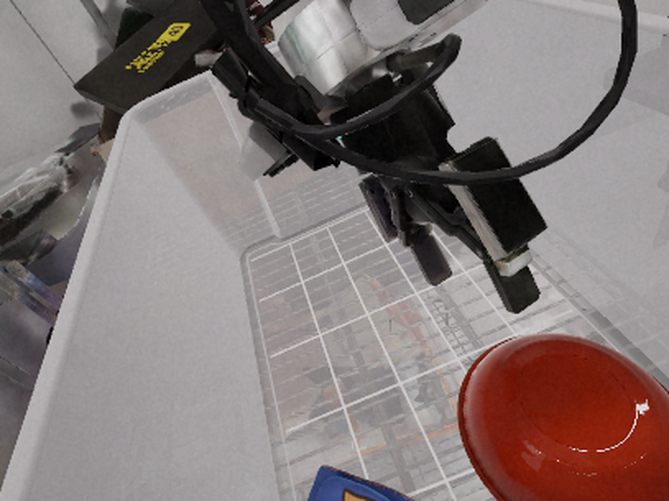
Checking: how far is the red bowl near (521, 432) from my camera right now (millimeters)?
Roughly 299mm from the viewpoint.
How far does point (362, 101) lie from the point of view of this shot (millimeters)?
Looks like 231mm.
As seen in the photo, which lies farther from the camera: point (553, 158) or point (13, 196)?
Looks like point (13, 196).
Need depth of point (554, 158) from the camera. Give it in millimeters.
Depth: 170mm.
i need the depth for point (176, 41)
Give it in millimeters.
559mm or so.
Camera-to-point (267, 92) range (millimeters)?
Around 149mm.
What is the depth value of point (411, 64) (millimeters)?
That's 203mm.
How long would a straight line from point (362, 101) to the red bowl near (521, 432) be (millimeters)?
Just about 250mm.
